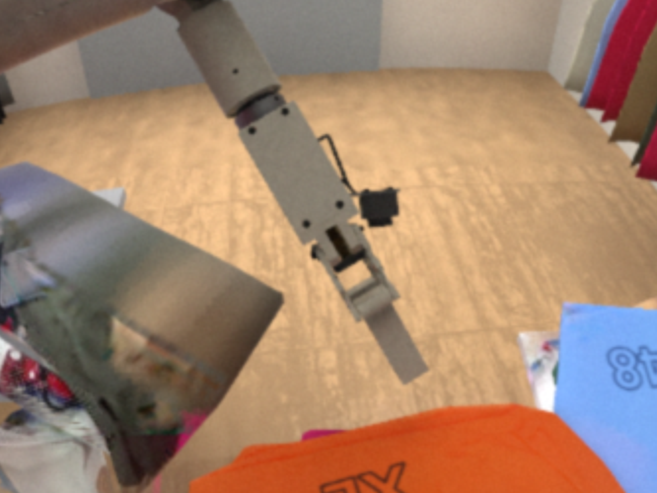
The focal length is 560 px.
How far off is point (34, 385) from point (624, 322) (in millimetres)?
566

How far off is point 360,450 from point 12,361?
34.6 cm

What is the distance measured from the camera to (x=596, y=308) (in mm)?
477

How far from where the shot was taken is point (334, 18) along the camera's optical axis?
2.09 metres

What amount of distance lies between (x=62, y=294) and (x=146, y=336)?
12.9 cm

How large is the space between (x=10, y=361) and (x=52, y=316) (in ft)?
0.40

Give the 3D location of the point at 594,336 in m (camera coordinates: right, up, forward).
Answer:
(0.234, -0.075, 0.451)

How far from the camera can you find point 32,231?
68.8 cm

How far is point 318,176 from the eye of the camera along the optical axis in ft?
1.11

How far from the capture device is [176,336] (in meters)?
0.59

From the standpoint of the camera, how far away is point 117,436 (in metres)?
0.51

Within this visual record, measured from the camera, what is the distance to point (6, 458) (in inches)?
19.36

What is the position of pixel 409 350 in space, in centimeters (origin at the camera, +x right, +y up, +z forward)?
(5.4, -6.9, 36.6)

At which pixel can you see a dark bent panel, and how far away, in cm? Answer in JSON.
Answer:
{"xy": [66, 277], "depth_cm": 63.2}

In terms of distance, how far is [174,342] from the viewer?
0.58 meters
